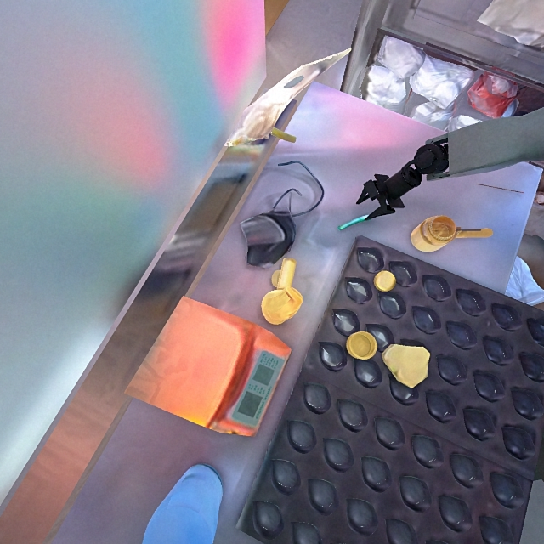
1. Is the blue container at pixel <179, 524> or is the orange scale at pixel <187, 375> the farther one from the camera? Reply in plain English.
The orange scale, I'd say.
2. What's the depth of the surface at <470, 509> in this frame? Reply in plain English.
Depth: 71.3 cm.
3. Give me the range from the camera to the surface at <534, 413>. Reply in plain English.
It's roughly 77.6 cm from the lens.
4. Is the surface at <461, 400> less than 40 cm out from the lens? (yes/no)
No
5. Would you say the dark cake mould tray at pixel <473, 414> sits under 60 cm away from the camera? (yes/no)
No
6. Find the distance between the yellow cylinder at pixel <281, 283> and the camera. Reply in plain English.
Approximately 82.9 cm.
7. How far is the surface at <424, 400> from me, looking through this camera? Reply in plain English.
77.2 cm, roughly.
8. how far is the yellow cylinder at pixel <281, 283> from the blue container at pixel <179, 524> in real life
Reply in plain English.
Somewhere around 54.5 cm.
